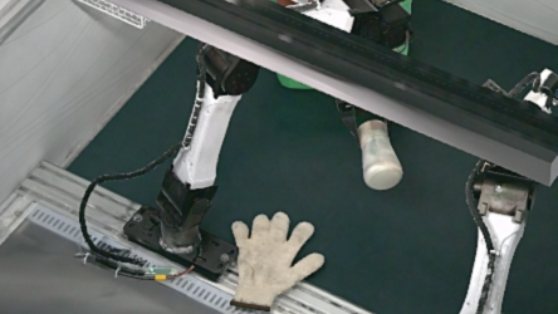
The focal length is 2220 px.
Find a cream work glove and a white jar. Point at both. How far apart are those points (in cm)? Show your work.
Cream work glove: at (264, 249), depth ≈ 375.8 cm
White jar: at (382, 155), depth ≈ 372.1 cm
Offset in the image plane ≈ 25.5 cm
Depth offset = 375.8 - 372.1 = 3.7 cm
Distance = √(offset in the image plane² + depth offset²) = √(25.5² + 3.7²) = 25.8 cm
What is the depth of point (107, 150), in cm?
396.0
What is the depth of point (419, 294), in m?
3.69
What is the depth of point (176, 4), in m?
2.88
